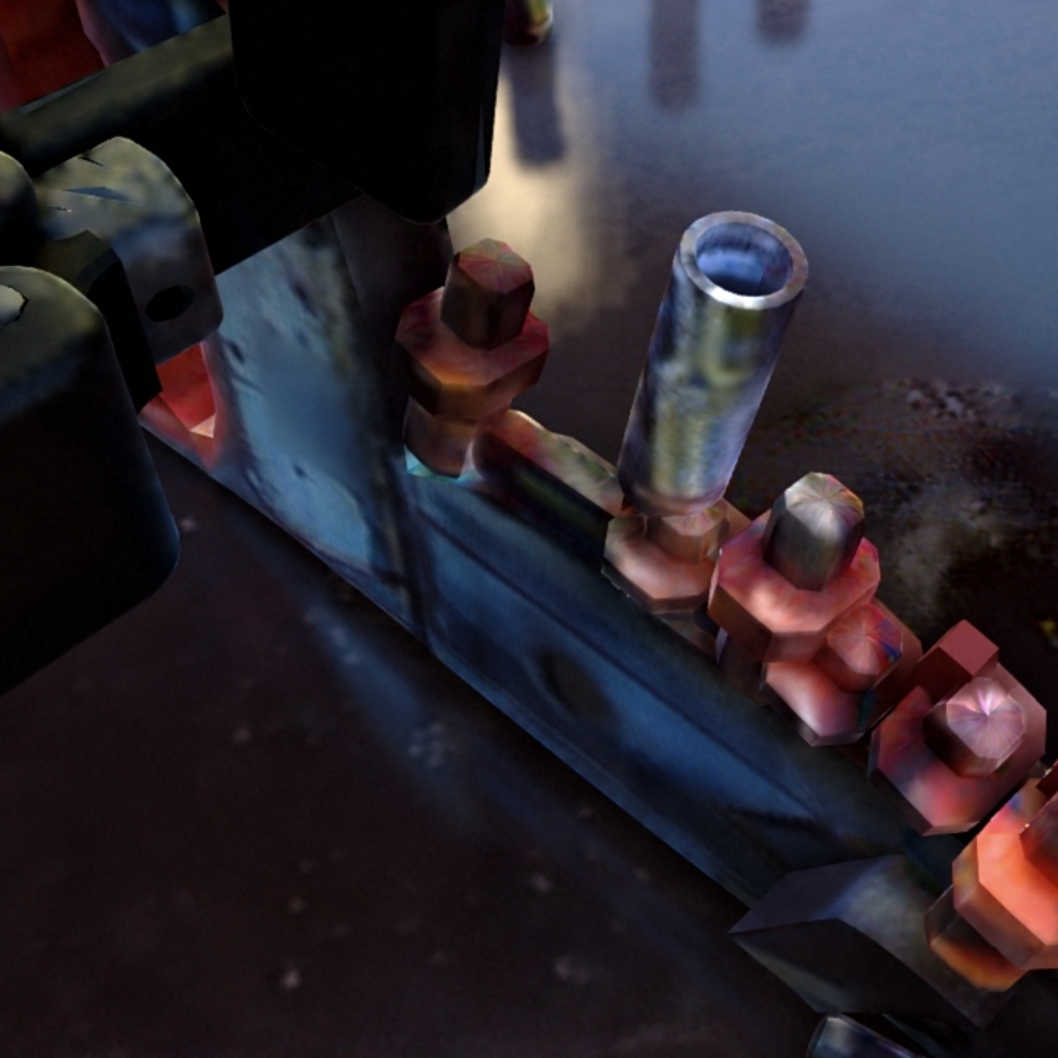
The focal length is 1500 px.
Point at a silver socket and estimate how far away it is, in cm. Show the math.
Position in the image: (684, 448)
Endpoints: (648, 347), (766, 387)
Span in the image = sqrt((766 - 648)^2 + (387 - 347)^2) = 125 px
Actual span: about 1.2 cm
Depth = focal length * actual span / span in the image = 1500 * 1.2 / 125 = 14.4 cm
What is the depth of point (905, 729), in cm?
14.3
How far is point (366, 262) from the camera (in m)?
0.169
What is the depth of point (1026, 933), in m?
0.131
